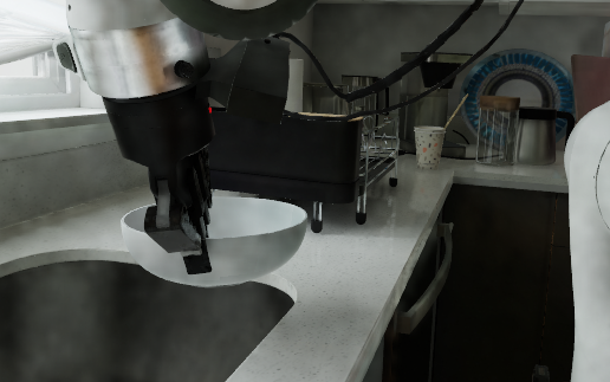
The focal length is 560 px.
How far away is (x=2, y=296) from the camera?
781 millimetres

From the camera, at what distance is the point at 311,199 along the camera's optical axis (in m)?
0.91

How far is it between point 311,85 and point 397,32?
0.65m

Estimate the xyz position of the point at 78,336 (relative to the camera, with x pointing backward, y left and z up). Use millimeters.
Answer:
(-861, 327, -210)

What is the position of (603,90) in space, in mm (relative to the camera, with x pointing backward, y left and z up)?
(-1479, -830, 279)

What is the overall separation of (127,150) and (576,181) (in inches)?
12.91

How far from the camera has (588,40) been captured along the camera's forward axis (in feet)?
6.24

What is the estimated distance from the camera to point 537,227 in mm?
1530

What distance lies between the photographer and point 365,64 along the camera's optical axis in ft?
7.20

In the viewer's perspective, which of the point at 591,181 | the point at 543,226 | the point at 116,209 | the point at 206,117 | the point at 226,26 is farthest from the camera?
the point at 543,226

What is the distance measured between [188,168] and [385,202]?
739 mm

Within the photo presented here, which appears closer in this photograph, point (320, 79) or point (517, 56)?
point (517, 56)

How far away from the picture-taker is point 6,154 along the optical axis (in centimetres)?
91.6

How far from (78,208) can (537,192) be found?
3.768 feet

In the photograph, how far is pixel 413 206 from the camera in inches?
43.97

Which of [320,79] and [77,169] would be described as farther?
[320,79]

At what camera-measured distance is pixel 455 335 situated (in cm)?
167.4
